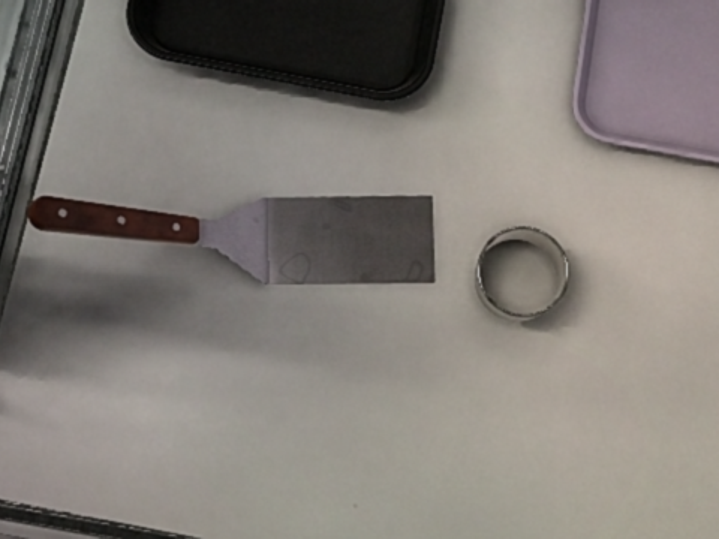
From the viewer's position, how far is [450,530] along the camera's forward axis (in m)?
0.844

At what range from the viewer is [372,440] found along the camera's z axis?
85.5 centimetres

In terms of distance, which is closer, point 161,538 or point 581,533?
point 581,533

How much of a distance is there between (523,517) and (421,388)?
123 mm

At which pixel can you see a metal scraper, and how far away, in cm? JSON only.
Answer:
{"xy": [297, 238], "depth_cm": 88.1}

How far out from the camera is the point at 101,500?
841 millimetres

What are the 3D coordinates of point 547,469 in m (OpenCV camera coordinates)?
(0.142, 0.151, 0.854)

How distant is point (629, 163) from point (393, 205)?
194 mm

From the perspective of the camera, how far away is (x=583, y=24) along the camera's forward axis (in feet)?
2.984

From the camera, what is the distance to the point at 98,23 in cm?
91.0

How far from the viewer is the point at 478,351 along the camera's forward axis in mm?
870

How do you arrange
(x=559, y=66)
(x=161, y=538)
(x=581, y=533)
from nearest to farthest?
(x=581, y=533), (x=559, y=66), (x=161, y=538)

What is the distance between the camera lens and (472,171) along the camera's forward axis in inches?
35.29

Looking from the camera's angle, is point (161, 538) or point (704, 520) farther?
point (161, 538)

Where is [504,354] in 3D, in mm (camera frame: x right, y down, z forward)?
(111, 65, 870)

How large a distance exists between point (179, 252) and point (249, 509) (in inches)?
7.97

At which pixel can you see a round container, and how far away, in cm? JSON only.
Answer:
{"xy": [523, 231], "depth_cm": 85.9}

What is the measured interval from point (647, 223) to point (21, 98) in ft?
1.641

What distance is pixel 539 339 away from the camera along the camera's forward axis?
87.3 cm
